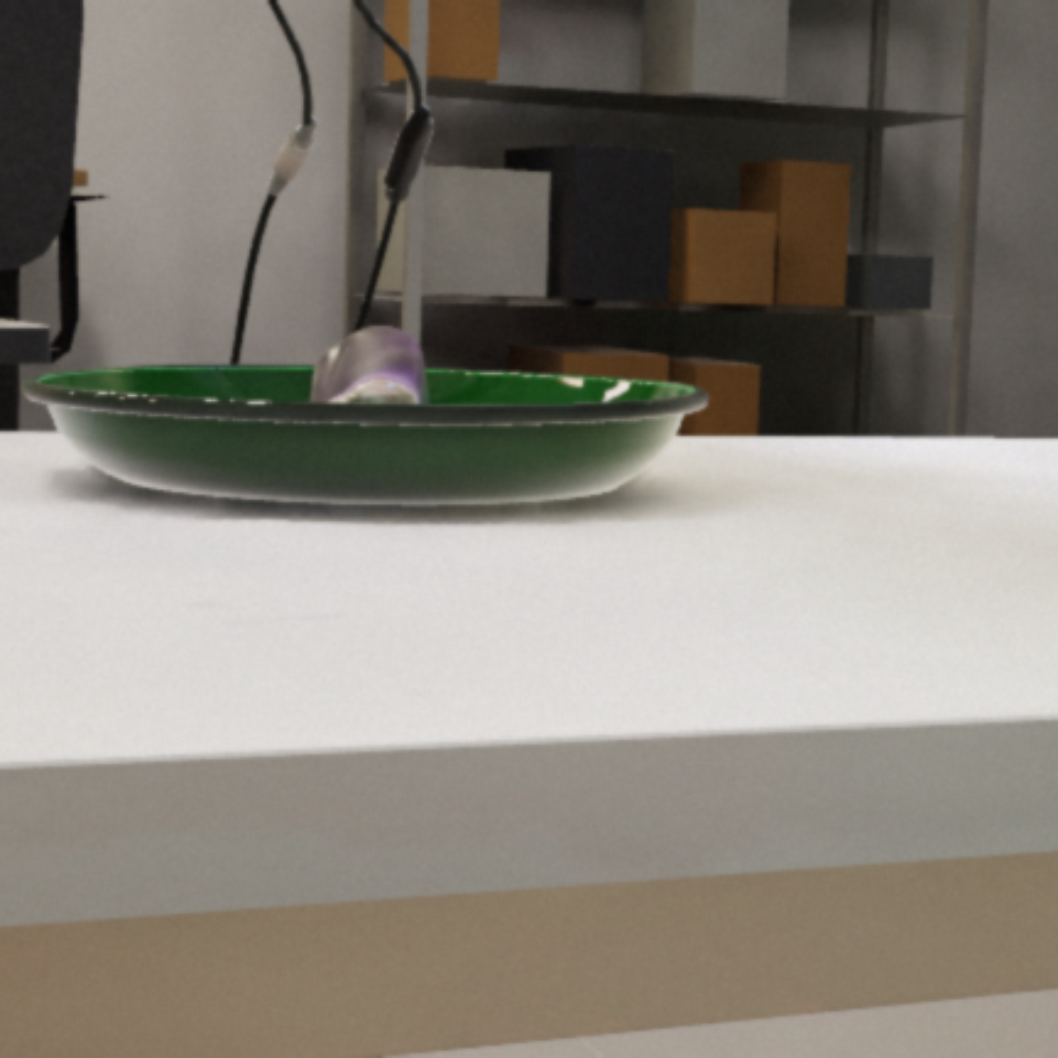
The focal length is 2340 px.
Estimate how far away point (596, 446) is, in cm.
72.0
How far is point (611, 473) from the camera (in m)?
0.740
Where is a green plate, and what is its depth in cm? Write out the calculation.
Location: (620, 417)
Opposite edges: (59, 429), (670, 441)
Span in pixels = √((670 - 59)² + (441 - 429)²) = 611 px
Real span ≈ 19.0 cm
Depth = focal length × real span / span in pixels = 2340 × 19.0 / 611 = 72.8 cm
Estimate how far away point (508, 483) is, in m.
0.709
